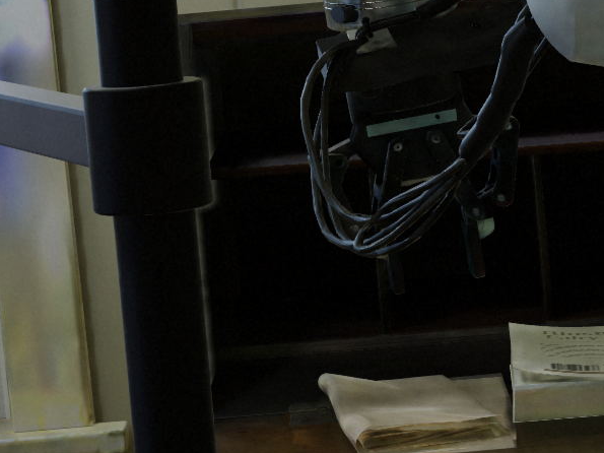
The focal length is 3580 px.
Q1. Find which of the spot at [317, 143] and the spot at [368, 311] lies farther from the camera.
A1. The spot at [368, 311]

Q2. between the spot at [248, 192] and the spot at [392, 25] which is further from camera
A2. The spot at [248, 192]

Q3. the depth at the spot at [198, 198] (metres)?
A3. 1.41 meters

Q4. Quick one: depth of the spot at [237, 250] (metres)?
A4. 2.88 meters

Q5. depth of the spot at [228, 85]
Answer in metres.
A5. 2.86 meters

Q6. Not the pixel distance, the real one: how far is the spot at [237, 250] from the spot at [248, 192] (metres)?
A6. 0.05 meters

